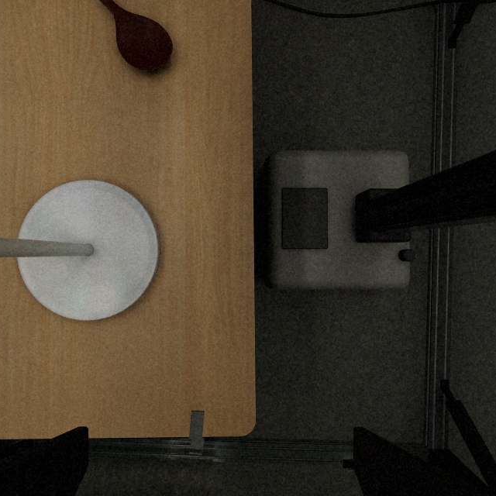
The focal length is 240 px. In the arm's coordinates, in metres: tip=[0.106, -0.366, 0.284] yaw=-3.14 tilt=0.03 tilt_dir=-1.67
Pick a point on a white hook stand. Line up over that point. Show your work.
White hook stand: at (67, 258)
Where the gripper would land: (234, 294)
Offset right in the image ~ -0.247 m
Offset up in the image ~ 0.054 m
Image right, in the arm's axes = (cos(yaw), sin(yaw)) = (cos(-3.14), sin(-3.14)) = (-1.000, -0.002)
Image up, in the arm's axes = (-sin(yaw), cos(yaw)) = (0.002, -1.000)
Move = offset right * image right + offset up * image up = -0.247 * (-1.000, -0.002) + 0.054 * (0.002, -1.000) = (0.247, -0.054) m
Target = tip + move = (0.106, -0.366) + (0.247, -0.054) = (0.353, -0.420) m
Length of the move = sqrt(0.247**2 + (-0.054)**2) = 0.253 m
Lined up before the move (within 0.02 m)? 0.253 >= 0.02, so no
